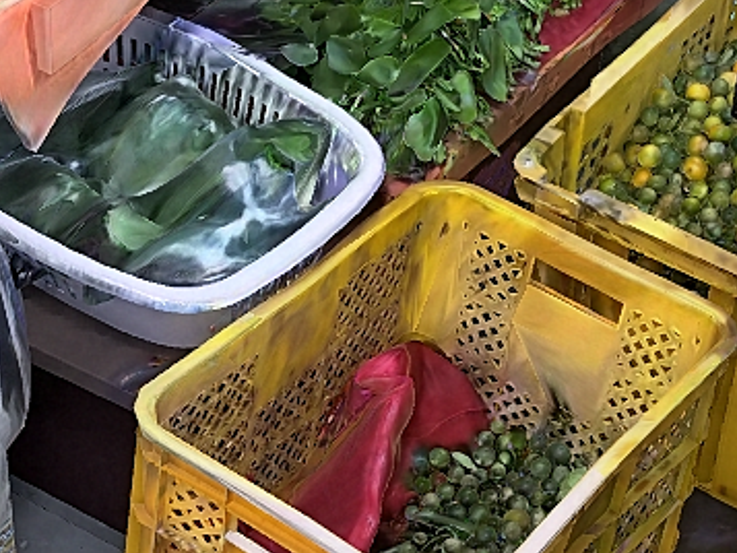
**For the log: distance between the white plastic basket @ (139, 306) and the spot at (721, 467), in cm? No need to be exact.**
about 67 cm

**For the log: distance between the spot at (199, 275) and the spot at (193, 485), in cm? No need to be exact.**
about 19 cm

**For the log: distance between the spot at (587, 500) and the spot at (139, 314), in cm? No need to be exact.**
about 43 cm

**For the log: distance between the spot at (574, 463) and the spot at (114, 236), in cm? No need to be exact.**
about 55 cm

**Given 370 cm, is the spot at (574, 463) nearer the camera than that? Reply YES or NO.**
YES

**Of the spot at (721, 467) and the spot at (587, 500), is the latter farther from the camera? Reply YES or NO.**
NO

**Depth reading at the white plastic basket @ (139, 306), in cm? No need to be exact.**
about 208 cm

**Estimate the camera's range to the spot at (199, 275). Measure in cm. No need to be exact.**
about 204 cm

